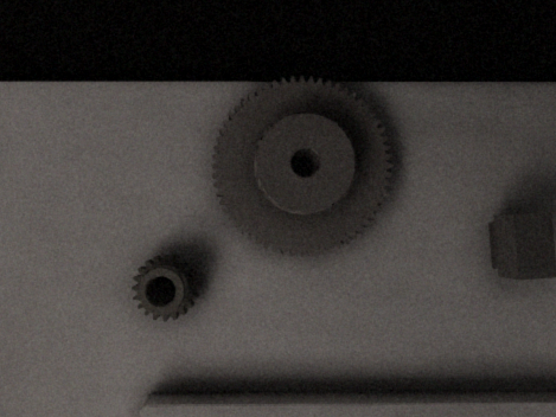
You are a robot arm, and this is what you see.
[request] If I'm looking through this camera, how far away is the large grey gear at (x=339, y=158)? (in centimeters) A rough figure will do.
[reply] The camera is 21 cm from the large grey gear at (x=339, y=158).
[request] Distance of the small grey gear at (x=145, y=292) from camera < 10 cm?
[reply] no
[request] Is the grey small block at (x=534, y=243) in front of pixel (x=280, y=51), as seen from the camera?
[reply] yes
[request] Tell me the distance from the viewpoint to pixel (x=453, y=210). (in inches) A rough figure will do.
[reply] Close to 9 in.
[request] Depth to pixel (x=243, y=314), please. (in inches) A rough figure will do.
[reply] Estimated at 9 in.
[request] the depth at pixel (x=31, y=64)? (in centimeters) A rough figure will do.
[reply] 23 cm or so.
